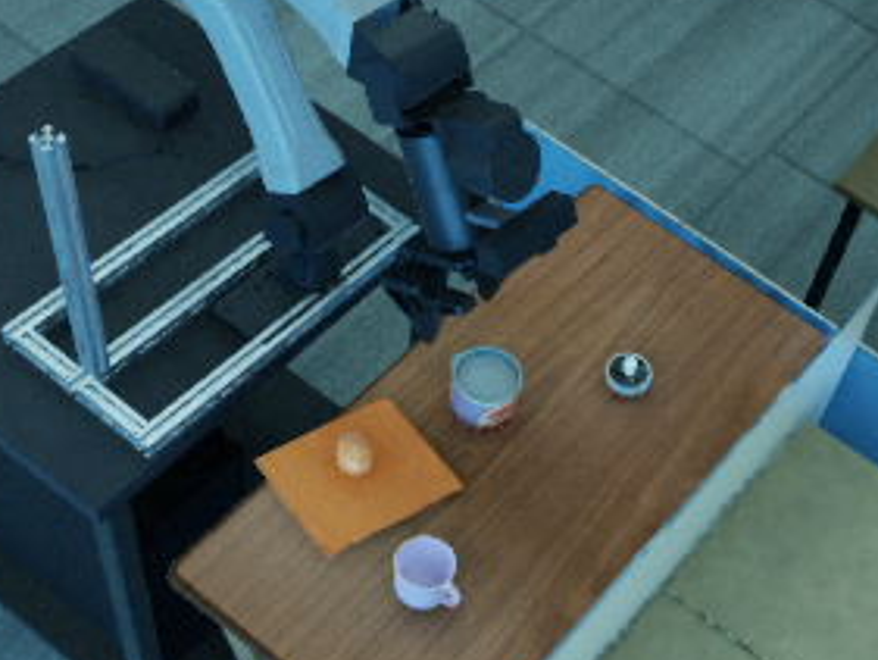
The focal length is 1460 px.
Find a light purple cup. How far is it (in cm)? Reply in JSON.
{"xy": [435, 561], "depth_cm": 128.8}
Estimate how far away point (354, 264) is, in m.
1.477
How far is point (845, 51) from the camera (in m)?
2.803
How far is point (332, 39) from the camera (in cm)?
113.9
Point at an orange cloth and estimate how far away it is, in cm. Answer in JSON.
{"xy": [407, 480], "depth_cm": 133.3}
